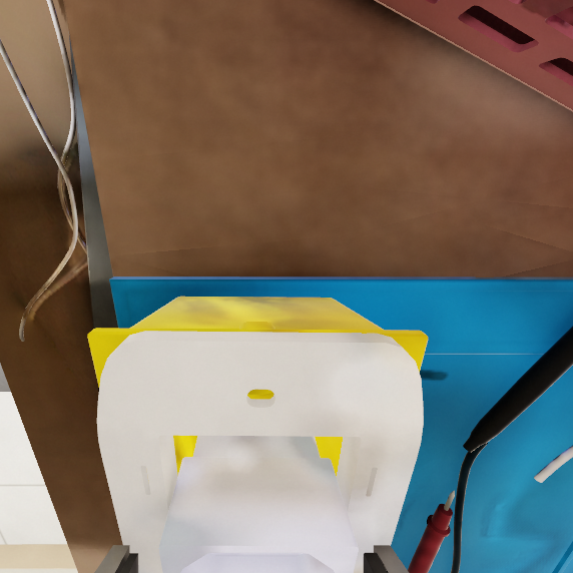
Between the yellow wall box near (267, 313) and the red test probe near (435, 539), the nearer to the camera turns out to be the yellow wall box.
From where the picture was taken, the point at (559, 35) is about 7 centimeters away.
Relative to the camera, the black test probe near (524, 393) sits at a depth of 12 centimeters.
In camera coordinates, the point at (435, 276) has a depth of 11 centimeters.
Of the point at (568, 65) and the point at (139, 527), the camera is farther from the point at (568, 65).
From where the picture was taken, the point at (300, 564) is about 7 centimeters away.
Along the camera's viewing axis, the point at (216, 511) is 6 centimeters out.
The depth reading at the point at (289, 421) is 6 centimeters.
